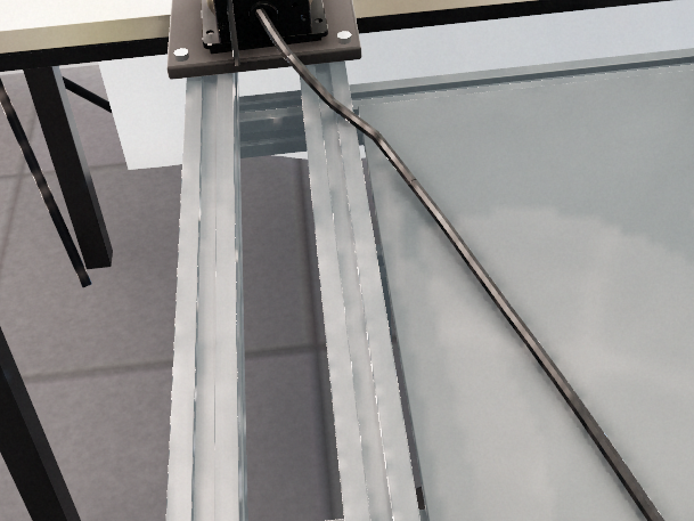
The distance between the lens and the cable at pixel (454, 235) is 56.7 centimeters.
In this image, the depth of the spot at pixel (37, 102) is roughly 147.7 centimeters.
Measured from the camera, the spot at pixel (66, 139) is 152.3 centimeters away.
